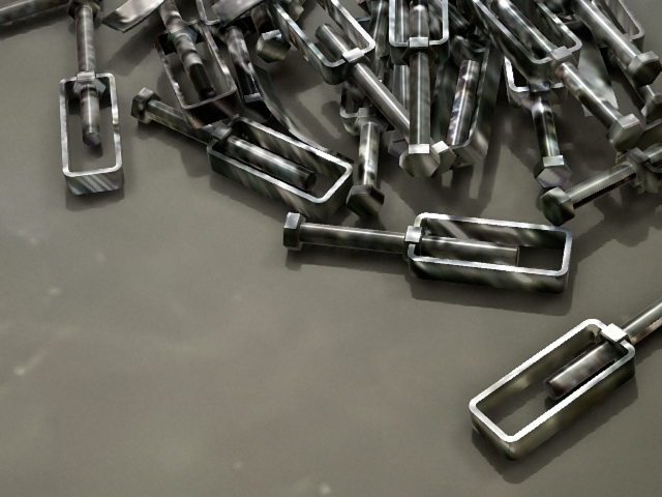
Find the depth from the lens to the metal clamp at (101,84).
about 0.760 m

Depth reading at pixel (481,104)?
about 0.695 m

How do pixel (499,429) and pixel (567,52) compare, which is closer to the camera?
pixel (499,429)

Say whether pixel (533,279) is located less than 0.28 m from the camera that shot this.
no

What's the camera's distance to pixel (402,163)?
about 0.663 m

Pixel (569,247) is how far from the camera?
about 0.653 m

